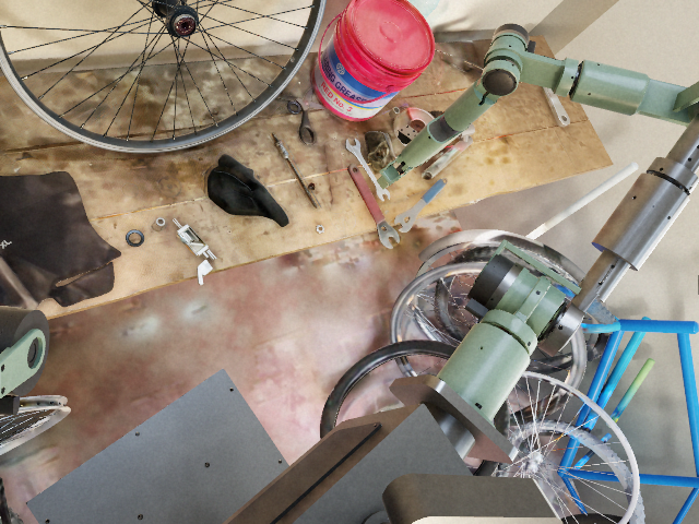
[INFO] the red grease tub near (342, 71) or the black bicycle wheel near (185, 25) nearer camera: the black bicycle wheel
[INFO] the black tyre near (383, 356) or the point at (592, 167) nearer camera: the point at (592, 167)
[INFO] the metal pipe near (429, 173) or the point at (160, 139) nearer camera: the point at (160, 139)
